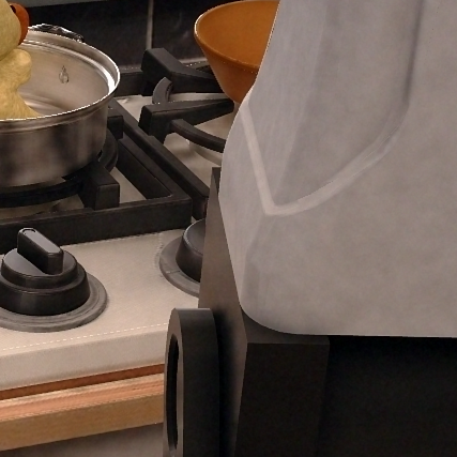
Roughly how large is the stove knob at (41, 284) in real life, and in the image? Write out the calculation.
Actual size: about 3.1 cm
Edge pixels: (3, 258), (76, 309)
Apparent size = sqrt((76 - 3)^2 + (309 - 258)^2) = 89 px
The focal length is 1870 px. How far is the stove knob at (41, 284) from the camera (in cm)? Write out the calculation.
Distance = focal length * actual size / apparent size = 1870 * 3.1 / 89 = 65.1 cm
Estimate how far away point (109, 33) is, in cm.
88.1
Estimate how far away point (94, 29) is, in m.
0.878
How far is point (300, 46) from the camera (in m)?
0.336
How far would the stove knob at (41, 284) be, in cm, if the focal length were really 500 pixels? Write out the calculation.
Distance = focal length * actual size / apparent size = 500 * 3.1 / 89 = 17.4 cm
